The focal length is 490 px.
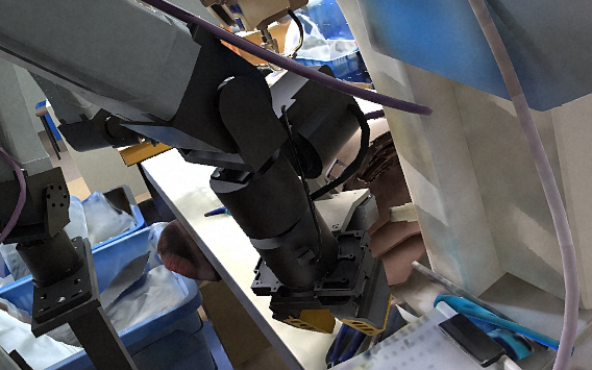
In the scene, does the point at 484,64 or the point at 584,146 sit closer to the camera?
the point at 484,64

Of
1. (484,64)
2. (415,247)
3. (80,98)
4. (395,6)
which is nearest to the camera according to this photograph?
(484,64)

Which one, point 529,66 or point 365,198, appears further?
point 365,198

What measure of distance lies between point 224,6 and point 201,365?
2.257 feet

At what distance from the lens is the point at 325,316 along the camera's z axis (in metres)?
0.447

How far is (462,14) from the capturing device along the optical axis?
0.250 meters

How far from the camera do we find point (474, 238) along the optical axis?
0.413 metres

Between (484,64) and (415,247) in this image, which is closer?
(484,64)

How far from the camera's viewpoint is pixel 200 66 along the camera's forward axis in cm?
27.2

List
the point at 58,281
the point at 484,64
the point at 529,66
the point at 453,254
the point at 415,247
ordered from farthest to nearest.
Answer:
the point at 58,281 → the point at 415,247 → the point at 453,254 → the point at 484,64 → the point at 529,66

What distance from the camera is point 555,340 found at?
0.348 m

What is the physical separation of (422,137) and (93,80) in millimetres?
230

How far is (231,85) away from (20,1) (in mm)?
109

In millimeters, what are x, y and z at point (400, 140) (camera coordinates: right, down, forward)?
(85, -36, 390)

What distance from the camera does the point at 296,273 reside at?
36.6cm

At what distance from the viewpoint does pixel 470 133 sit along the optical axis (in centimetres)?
36.9

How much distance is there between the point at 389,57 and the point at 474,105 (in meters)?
0.072

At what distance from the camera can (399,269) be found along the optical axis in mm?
482

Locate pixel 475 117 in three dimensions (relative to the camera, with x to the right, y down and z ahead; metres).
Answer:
(0.132, -0.050, 0.354)

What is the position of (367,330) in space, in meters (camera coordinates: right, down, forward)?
(0.061, 0.124, 0.413)

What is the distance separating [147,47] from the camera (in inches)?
9.91

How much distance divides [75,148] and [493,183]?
0.657 m

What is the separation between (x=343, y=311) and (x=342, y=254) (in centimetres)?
4.4
